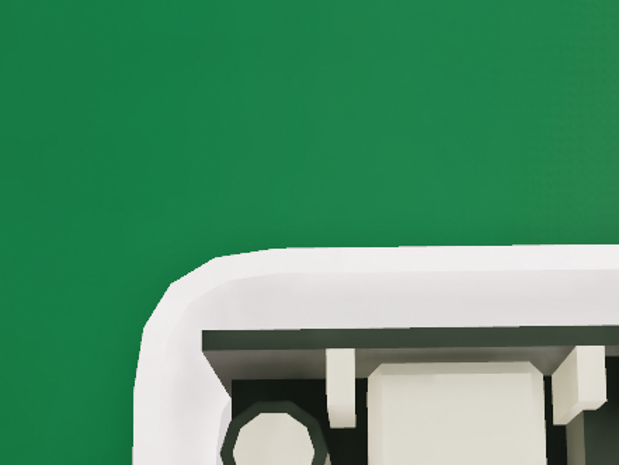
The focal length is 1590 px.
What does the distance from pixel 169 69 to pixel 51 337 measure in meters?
0.030

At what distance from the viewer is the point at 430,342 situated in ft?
0.375

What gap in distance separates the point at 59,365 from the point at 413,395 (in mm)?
54

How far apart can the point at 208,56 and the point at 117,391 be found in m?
0.036

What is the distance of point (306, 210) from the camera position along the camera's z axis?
0.162 metres

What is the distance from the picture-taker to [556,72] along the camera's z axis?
6.48 inches

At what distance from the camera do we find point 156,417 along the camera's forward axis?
11.2 centimetres

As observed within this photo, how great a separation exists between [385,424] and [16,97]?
2.68 inches

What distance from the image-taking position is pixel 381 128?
6.46 inches

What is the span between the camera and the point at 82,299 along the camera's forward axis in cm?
16.1

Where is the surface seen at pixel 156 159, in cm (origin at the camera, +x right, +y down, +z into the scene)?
(-1.6, -0.7, 16.4)

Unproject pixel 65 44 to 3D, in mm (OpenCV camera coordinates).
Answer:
(-25, -20, 168)

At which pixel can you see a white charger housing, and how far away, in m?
(308, 455), 0.116 m

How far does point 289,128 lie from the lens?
0.164 m

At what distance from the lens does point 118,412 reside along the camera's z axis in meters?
0.158
